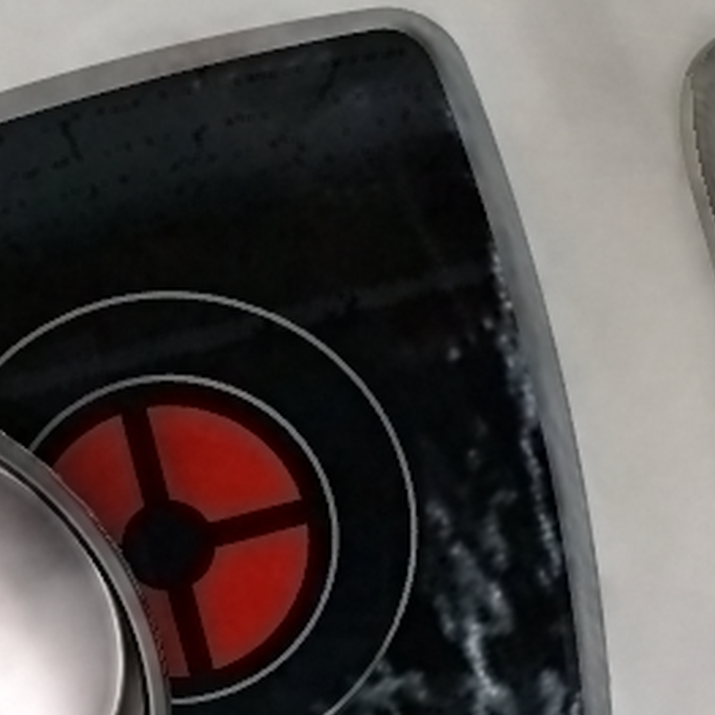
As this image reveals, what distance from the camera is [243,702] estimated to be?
0.122m

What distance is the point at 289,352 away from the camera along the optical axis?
0.422 feet

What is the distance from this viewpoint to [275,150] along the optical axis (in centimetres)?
13.1

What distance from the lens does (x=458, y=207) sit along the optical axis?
0.139m

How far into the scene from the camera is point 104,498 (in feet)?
0.391

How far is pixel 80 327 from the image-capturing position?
12.1cm

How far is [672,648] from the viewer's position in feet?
0.488

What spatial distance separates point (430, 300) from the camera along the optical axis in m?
0.136

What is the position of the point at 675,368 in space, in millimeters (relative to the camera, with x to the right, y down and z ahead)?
(71, 1, 153)

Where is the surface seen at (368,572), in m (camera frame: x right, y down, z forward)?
(0.003, 0.039, 0.129)

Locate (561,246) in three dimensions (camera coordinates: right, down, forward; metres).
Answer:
(0.043, -0.023, 0.148)

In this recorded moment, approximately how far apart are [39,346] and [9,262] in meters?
0.017

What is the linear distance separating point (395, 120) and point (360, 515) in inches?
2.94

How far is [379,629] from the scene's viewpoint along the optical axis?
0.129 m
